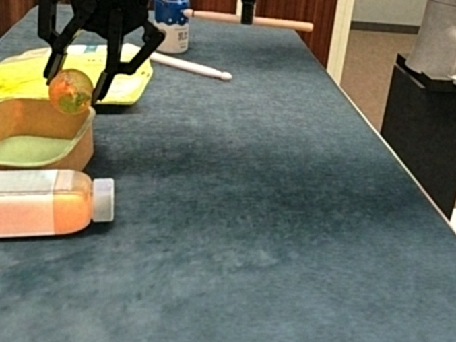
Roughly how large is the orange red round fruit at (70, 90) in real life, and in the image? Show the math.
Actual span ≈ 4.8 cm
Endpoints: (65, 113), (75, 68)
Apparent span = √((75 − 65)² + (113 − 68)²) = 46 px
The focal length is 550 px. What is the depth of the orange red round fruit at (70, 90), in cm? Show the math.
Distance = focal length × actual span / apparent span = 550 × 4.8 / 46 = 57.4 cm
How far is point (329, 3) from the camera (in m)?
2.157
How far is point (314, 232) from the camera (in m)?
0.564
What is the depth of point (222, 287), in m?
0.473
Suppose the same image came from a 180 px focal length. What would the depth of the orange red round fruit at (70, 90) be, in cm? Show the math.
Distance = focal length × actual span / apparent span = 180 × 4.8 / 46 = 18.8 cm
